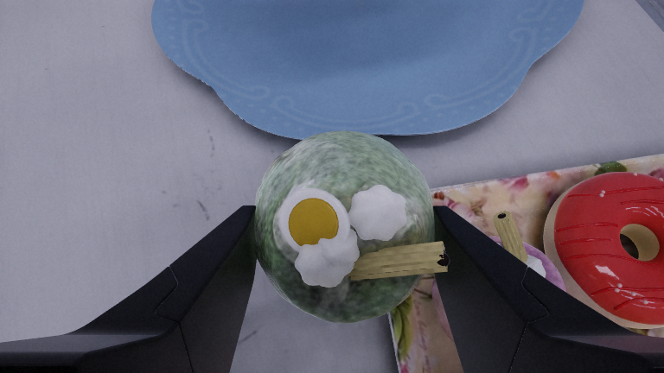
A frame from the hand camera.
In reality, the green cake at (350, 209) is 5cm wide.
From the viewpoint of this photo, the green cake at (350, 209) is 9cm away.
